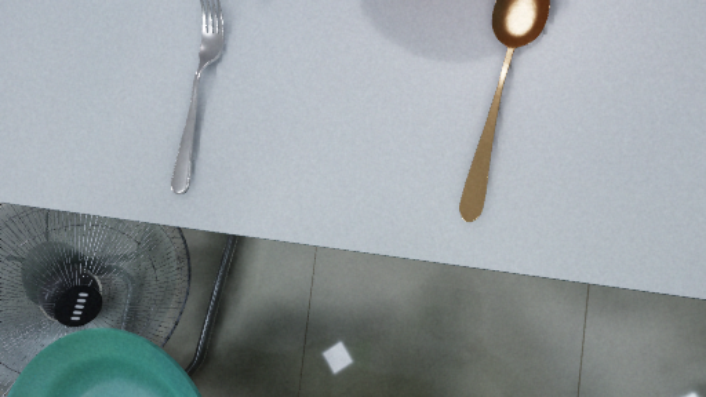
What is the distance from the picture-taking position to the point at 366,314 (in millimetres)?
1248

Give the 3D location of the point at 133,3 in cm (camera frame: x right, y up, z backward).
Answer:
(-23.2, 20.6, -58.6)

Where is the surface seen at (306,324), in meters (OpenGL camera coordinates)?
(-0.108, -0.294, -1.294)

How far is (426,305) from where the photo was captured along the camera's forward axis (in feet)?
3.95

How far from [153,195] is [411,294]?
770 millimetres

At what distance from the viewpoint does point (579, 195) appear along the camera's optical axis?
0.42 metres

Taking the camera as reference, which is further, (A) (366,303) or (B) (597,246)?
(A) (366,303)

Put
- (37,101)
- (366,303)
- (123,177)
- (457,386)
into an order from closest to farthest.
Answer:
(123,177), (37,101), (457,386), (366,303)

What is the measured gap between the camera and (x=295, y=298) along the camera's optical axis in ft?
4.30

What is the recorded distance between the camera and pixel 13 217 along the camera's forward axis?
37.93 inches

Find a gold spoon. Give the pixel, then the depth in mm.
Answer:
(532, 17), 443 mm

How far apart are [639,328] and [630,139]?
2.594ft

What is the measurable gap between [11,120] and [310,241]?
0.40 metres

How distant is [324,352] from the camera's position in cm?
127.3

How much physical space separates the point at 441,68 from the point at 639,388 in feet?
2.90

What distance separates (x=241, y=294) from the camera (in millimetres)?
1360

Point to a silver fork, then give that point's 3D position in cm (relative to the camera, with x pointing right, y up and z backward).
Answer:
(182,161), at (-16.5, 3.5, -53.8)

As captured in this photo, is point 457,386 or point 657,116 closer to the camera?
point 657,116

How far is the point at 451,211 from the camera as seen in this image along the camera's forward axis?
0.45 m
